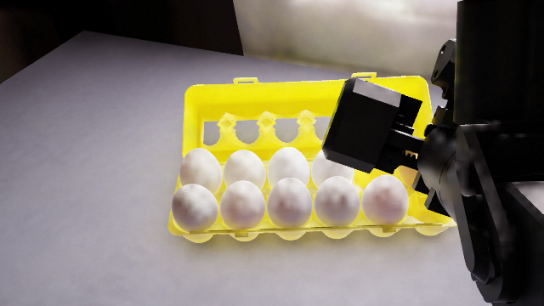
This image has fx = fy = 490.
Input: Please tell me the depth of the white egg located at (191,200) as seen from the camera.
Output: About 16.7 inches.
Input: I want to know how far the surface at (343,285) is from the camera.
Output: About 16.4 inches.
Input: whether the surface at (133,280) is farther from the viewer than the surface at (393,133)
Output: Yep.
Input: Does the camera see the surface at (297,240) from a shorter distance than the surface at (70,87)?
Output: Yep.
